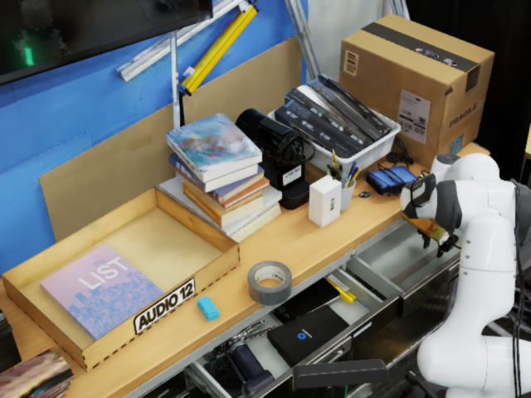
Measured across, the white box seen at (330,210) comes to 0.09 metres.
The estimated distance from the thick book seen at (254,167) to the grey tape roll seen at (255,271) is 0.28 metres.
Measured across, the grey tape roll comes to 0.11 metres.
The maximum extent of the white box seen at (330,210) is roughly 0.14 metres.
